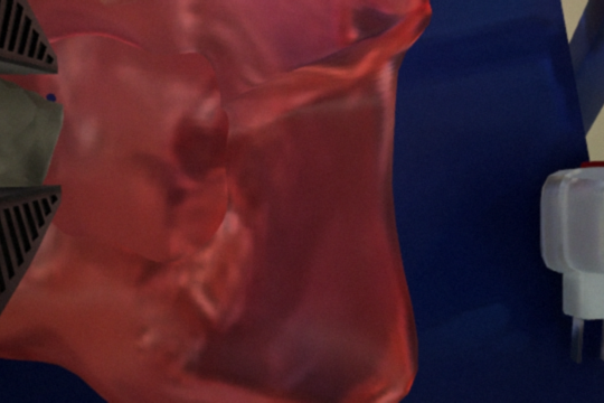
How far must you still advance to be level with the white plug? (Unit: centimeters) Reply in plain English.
Depth-wise, along the approach, the white plug lies in front of the fingers by 8.8 cm.

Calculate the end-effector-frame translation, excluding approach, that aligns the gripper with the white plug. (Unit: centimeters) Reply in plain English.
To face the white plug head-on, the hand should translate 17.1 cm to the right and 3.1 cm down.

